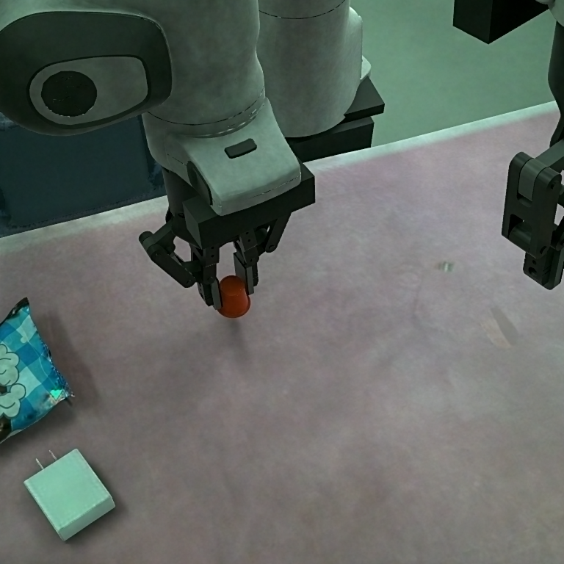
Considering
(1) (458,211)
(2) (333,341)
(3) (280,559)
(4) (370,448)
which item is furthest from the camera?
(1) (458,211)

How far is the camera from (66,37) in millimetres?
503

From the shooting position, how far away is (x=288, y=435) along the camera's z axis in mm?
735

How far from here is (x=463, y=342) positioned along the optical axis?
2.584 feet

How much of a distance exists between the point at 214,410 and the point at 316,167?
0.947ft

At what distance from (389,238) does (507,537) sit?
0.986ft

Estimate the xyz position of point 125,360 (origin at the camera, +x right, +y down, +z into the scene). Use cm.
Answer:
(-13.8, 6.9, 77.3)

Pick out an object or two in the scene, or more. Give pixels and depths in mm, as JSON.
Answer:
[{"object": "white charger plug", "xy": [60, 488], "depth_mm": 682}]

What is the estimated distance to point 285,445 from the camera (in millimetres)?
730

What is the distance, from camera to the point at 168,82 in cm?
54.7

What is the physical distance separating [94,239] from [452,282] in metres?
0.343

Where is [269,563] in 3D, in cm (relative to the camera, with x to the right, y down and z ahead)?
(-0.9, 21.7, 67.6)

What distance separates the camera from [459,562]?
678 mm

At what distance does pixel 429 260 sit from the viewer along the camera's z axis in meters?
0.838

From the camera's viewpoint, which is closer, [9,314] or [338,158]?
[9,314]

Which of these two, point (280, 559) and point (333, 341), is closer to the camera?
point (280, 559)

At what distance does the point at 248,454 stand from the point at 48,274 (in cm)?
26.2

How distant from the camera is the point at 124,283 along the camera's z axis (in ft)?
2.684
